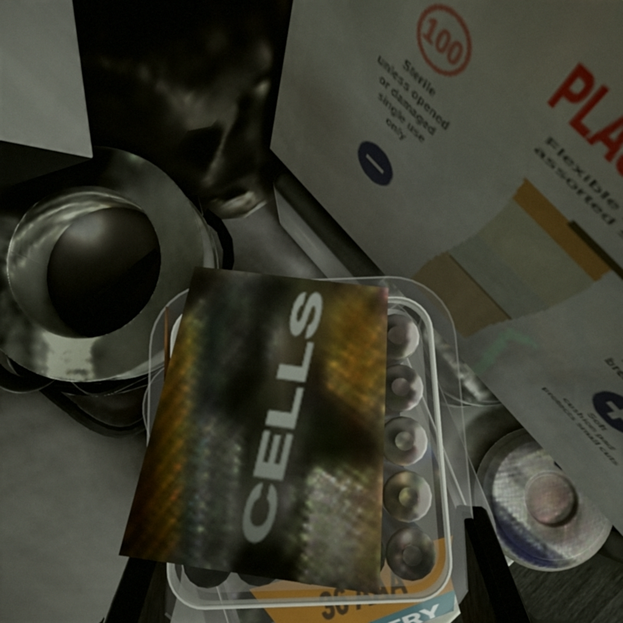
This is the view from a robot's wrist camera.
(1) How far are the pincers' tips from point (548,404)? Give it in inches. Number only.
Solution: 2.5
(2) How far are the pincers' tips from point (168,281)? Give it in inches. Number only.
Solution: 2.7
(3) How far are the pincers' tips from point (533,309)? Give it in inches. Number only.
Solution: 2.8
